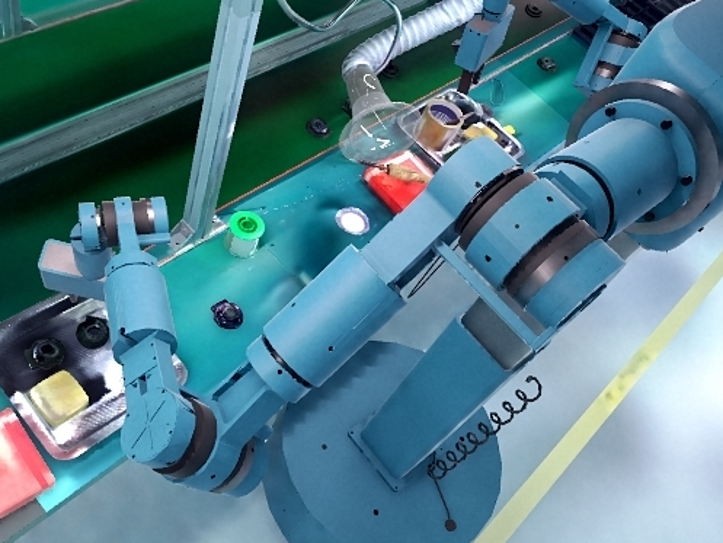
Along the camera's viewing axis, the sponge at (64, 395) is 109 centimetres out.
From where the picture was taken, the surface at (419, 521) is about 169 centimetres away.
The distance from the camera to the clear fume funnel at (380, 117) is 159 centimetres.
